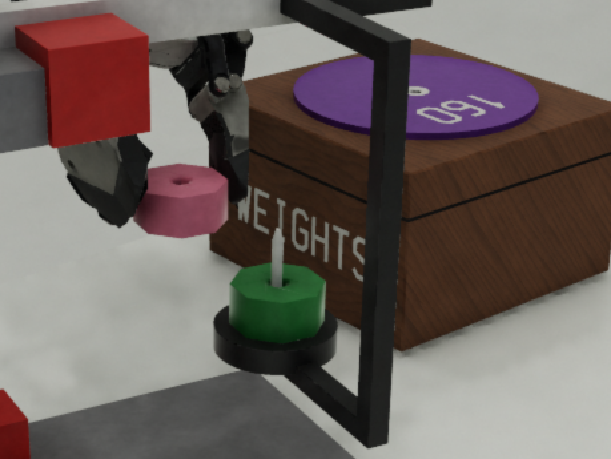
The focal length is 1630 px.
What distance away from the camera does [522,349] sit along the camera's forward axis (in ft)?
2.911

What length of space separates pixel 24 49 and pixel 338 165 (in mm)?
297

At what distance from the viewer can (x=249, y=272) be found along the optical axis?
736 millimetres

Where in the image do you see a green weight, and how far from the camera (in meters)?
[258, 307], 0.712 meters

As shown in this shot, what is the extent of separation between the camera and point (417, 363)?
34.22 inches

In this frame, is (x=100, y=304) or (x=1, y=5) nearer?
(x=1, y=5)

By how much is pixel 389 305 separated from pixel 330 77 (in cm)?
33.6

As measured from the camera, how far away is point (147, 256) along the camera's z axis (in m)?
0.989

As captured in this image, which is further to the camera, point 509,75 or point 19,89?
point 509,75

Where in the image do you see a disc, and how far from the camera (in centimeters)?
[454, 91], 94.3 centimeters

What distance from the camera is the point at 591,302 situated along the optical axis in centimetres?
94.2

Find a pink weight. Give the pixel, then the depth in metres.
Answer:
[177, 209], 0.725 metres

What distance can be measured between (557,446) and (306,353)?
6.07 inches

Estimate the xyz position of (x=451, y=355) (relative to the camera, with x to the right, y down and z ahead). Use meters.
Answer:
(0.079, 0.068, 0.878)

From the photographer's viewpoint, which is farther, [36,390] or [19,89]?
[36,390]

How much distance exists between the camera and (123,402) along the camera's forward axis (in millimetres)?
803

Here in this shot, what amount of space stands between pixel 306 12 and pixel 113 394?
0.267 meters

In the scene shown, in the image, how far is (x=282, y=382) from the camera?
0.847m

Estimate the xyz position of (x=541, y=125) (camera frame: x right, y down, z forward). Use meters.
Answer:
(0.129, -0.057, 0.904)

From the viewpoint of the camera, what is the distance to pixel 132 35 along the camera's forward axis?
23.77 inches
